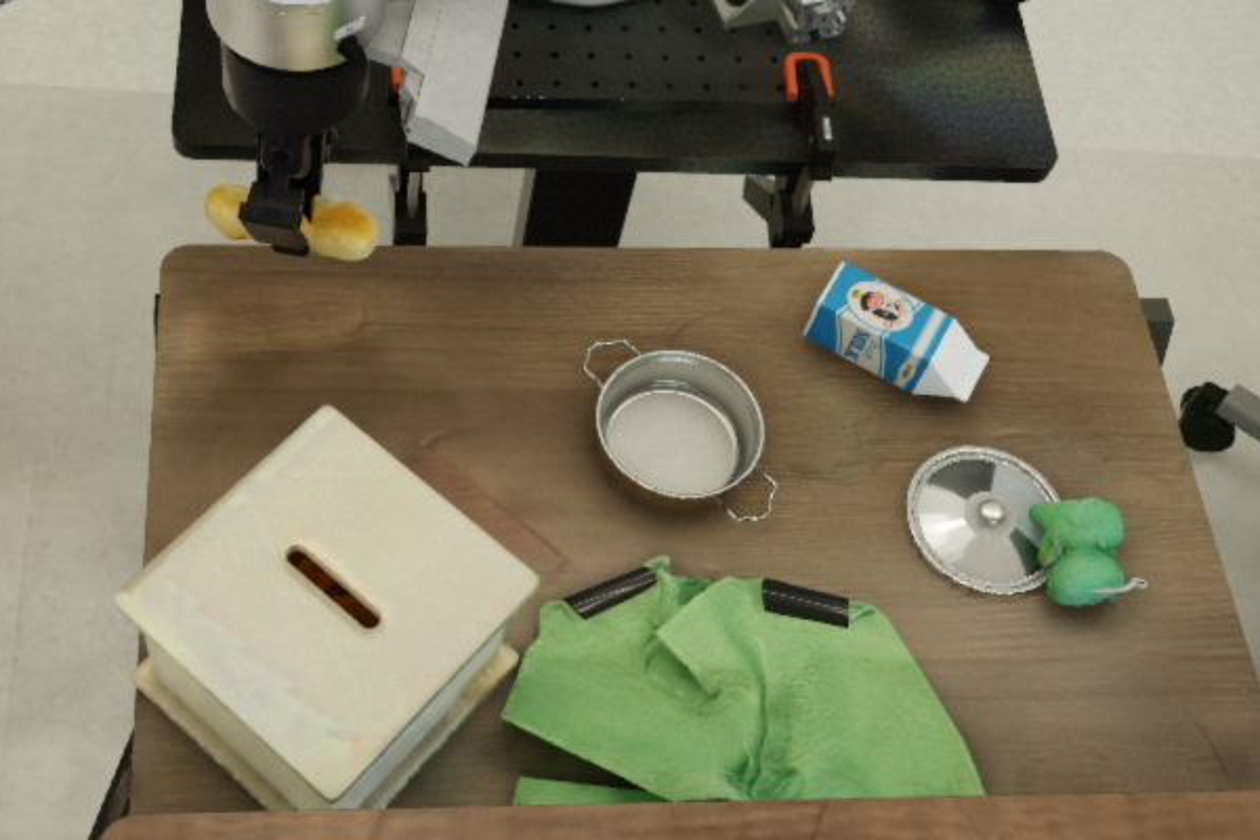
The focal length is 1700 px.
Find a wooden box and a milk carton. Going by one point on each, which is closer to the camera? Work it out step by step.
Wooden box: pixel (257, 675), depth ≈ 80.8 cm
Milk carton: pixel (952, 360), depth ≈ 102.9 cm
Depths: 80.8 < 102.9
Closer: wooden box
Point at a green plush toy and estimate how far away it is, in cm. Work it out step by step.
Position in the image: (1082, 549)
Edge pixels: (1071, 500), (1100, 600)
Size in the image = √((1100 - 1071)² + (600 - 500)²) = 104 px
Real size ≈ 5.9 cm
Depth = focal length · real size / size in the image = 1700 · 5.9 / 104 = 96.4 cm
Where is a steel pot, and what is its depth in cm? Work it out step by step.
Position in the image: (679, 454)
Edge pixels: (594, 415), (762, 445)
Size in the image = √((762 - 594)² + (445 - 415)²) = 171 px
Real size ≈ 10.0 cm
Depth = focal length · real size / size in the image = 1700 · 10.0 / 171 = 99.4 cm
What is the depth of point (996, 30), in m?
1.215
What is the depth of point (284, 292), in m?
1.057
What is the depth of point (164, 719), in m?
0.905
